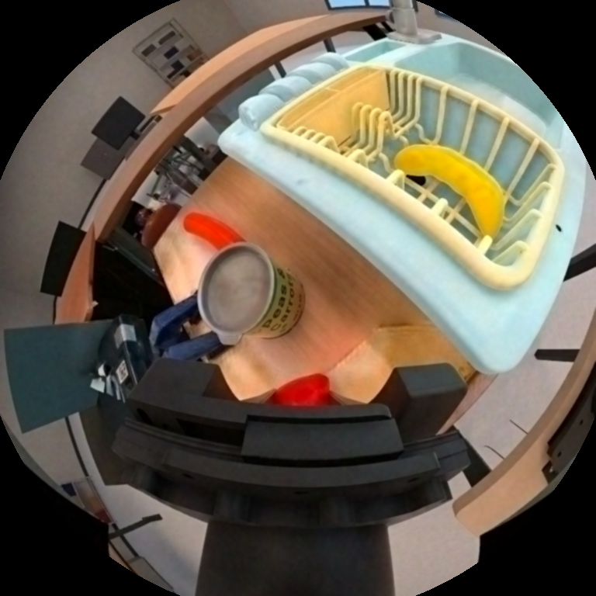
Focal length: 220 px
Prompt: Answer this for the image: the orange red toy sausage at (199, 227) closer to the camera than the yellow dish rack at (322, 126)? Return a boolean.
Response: false

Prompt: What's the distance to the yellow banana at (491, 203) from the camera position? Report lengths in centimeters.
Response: The camera is 8.7 centimeters from the yellow banana at (491, 203).

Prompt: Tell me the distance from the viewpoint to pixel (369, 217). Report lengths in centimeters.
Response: That's 9.0 centimeters.

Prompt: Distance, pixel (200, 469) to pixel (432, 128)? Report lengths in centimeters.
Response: About 24.0 centimeters apart.

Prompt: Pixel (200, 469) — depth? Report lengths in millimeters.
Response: The camera is 26 millimeters from pixel (200, 469).

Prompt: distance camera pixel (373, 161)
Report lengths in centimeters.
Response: I'd say 13.0 centimeters.

